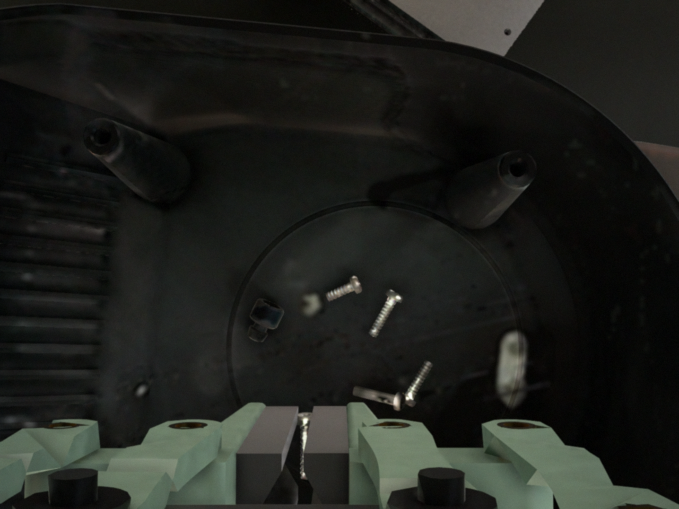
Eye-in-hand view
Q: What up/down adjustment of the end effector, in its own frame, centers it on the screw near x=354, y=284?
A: 3.9 cm up.
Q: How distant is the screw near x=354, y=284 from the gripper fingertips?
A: Roughly 6.2 cm.
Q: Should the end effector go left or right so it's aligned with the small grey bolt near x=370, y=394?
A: Right.
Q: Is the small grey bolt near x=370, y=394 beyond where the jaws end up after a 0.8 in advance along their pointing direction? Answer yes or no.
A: Yes.
